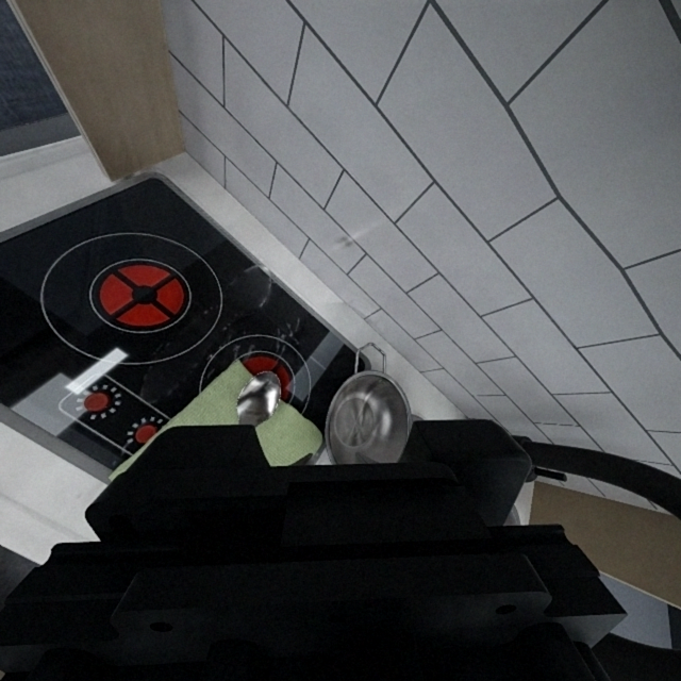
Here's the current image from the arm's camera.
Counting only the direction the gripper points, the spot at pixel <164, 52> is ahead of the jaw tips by 4.7 in.
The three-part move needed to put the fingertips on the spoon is 2.4 in to the left, 0.2 in up and 1.9 in forward.
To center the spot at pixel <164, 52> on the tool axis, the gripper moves 4.5 in to the left and 9.9 in up.
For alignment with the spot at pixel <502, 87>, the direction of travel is right.
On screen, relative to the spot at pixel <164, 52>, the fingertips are lower.
